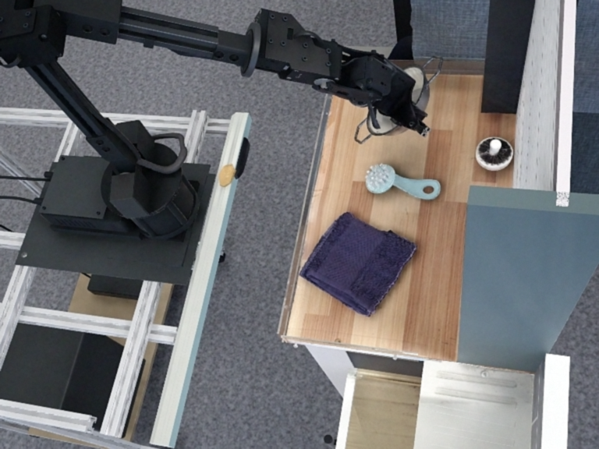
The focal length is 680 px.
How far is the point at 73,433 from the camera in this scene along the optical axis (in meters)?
1.10

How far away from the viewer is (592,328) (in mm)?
1338

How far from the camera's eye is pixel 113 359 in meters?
1.26

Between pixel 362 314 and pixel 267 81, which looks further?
pixel 267 81

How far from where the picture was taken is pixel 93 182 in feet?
2.93

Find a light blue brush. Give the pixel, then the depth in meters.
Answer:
(381, 179), 0.857 meters

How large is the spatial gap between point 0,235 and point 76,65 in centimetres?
104.0

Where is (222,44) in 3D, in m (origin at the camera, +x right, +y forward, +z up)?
(-0.069, 0.614, 0.163)

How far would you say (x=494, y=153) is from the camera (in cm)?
84.5

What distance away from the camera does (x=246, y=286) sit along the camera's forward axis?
152.0cm

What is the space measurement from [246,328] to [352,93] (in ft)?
2.94

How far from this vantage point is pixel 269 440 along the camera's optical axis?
1.37 m

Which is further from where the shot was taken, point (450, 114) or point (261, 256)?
point (261, 256)

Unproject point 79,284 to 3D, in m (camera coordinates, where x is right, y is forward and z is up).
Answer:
(-0.486, 1.502, -0.134)

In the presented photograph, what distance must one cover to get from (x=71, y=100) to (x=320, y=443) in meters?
0.91

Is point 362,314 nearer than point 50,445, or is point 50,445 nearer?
point 362,314

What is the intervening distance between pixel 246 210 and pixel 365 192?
0.75 meters

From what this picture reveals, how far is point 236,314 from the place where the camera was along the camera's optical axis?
1496 millimetres

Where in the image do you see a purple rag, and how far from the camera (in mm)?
(373,268), 828 mm
